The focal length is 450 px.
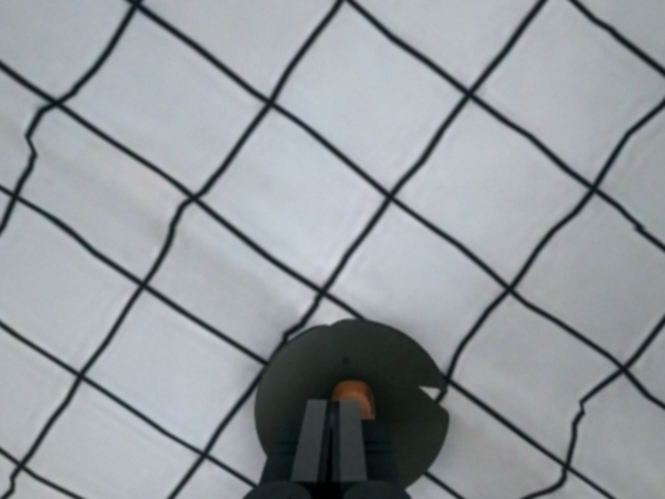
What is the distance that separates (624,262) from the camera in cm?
13.9

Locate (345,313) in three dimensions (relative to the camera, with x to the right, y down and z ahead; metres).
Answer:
(0.004, 0.020, 0.135)

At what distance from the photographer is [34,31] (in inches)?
5.33

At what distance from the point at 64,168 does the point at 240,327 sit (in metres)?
0.070

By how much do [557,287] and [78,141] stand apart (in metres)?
0.151

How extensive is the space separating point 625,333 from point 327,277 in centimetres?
9.9

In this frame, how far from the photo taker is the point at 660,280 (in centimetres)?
13.9

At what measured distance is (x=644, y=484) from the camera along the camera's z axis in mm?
145

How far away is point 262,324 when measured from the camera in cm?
14.3

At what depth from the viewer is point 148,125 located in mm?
137

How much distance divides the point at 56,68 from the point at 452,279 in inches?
5.33

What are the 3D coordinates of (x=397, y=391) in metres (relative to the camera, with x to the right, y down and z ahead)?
(0.020, 0.043, 0.133)

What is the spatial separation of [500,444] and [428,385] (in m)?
0.030

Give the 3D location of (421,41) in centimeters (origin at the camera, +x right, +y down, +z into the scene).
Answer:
(2.7, -6.2, 13.3)

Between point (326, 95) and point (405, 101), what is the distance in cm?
2.4

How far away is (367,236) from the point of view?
140 mm

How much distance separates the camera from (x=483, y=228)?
0.456 ft

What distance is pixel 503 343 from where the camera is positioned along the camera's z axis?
144 mm
